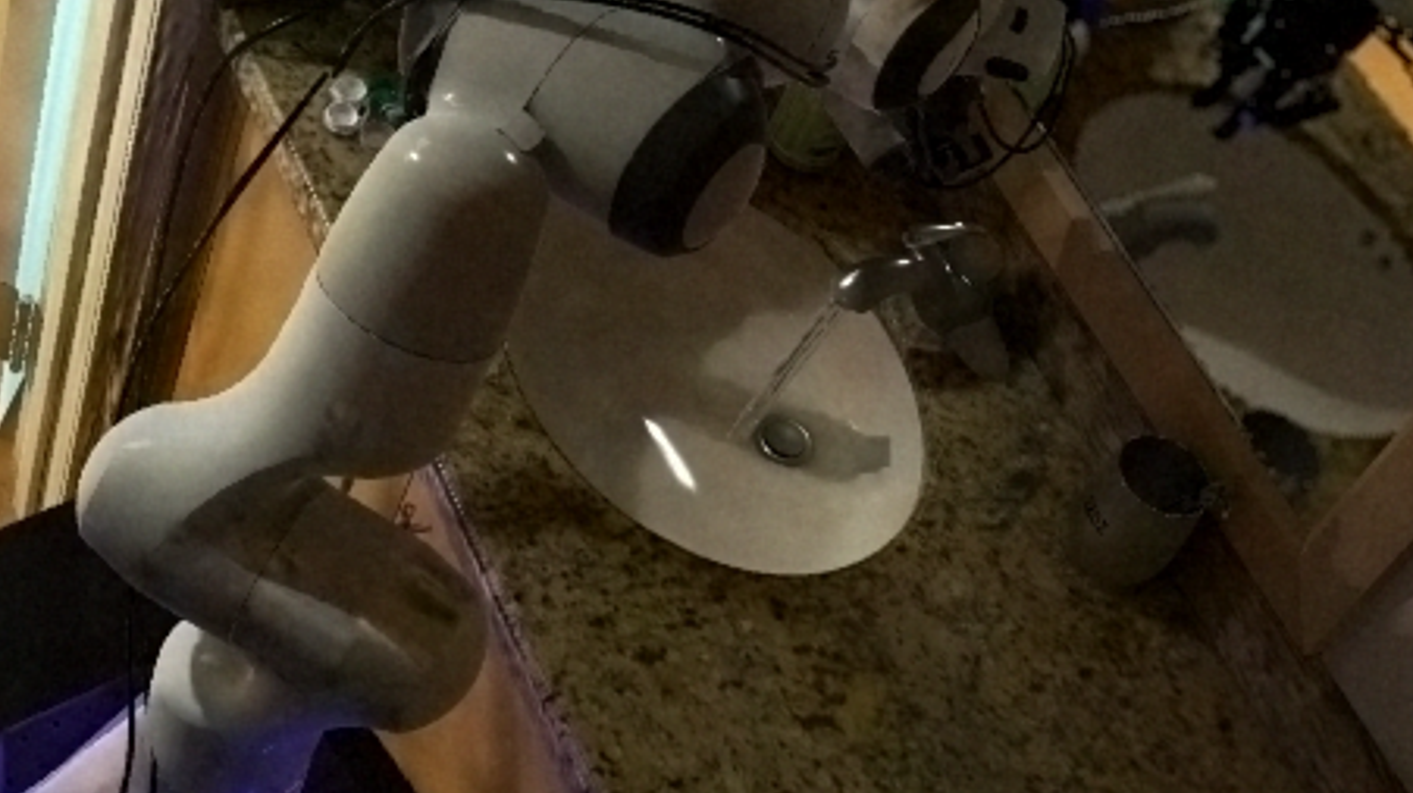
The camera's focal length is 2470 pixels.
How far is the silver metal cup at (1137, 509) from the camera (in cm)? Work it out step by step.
Actual span ~ 12.2 cm
Opposite edges: (1090, 573), (1184, 447)
Span in pixels = sqrt((1184 - 1090)**2 + (573 - 447)**2) = 157 px
Distance from the camera = focal length * actual span / span in pixels = 2470 * 12.2 / 157 = 191.9 cm
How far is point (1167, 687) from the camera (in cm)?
190.9
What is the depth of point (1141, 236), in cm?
196.1
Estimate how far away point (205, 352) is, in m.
2.362
